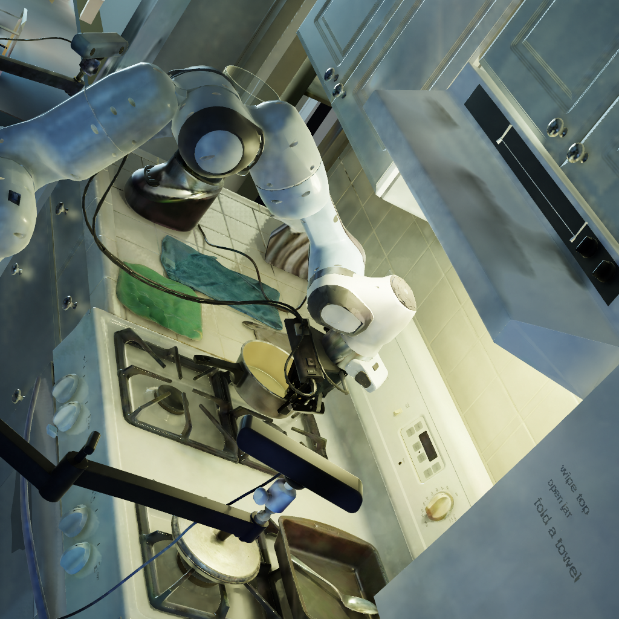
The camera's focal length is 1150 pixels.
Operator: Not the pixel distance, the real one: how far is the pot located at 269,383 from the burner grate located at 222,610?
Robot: 0.59 m
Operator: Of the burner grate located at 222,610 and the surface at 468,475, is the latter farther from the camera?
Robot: yes
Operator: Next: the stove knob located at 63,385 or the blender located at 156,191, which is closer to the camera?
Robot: the stove knob
